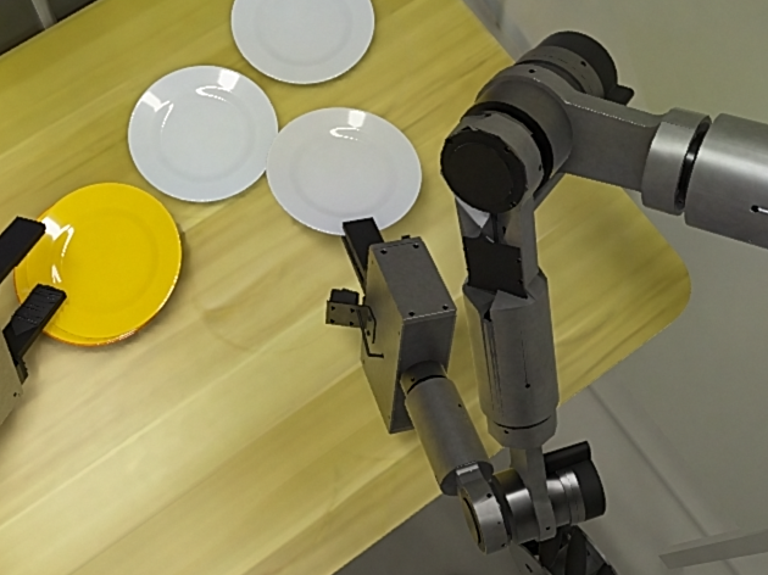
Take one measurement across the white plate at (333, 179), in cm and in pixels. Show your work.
Physical span ≈ 14.3 cm
Edge pixels: (268, 180), (419, 160)
Span in the image = √((419 − 268)² + (180 − 160)²) = 152 px
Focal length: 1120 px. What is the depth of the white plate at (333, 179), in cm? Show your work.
Distance from the camera = focal length × physical span ÷ span in the image = 1120 × 14.3 ÷ 152 = 105.4 cm
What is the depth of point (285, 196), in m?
1.014
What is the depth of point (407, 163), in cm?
104.9
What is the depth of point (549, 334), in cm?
70.1
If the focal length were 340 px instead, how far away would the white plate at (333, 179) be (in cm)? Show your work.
Distance from the camera = focal length × physical span ÷ span in the image = 340 × 14.3 ÷ 152 = 32.0 cm
